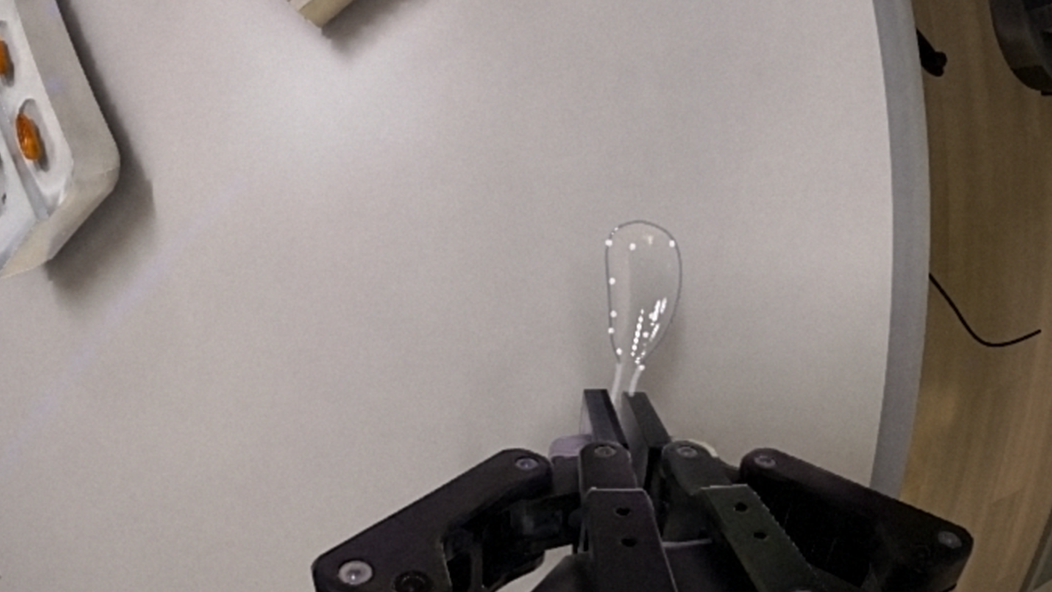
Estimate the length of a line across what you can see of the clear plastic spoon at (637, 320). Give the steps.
Physical size ≈ 1.8 cm
Edges: (608, 322), (672, 319)
Size in the image = √((672 - 608)² + (322 - 319)²) = 64 px
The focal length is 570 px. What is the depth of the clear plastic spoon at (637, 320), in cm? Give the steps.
Distance from the camera = focal length × physical size / size in the image = 570 × 1.8 / 64 = 16.0 cm
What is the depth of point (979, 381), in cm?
103.4
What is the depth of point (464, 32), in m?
0.189
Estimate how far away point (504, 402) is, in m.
0.225
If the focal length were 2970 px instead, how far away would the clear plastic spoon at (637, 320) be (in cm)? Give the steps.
Distance from the camera = focal length × physical size / size in the image = 2970 × 1.8 / 64 = 83.5 cm
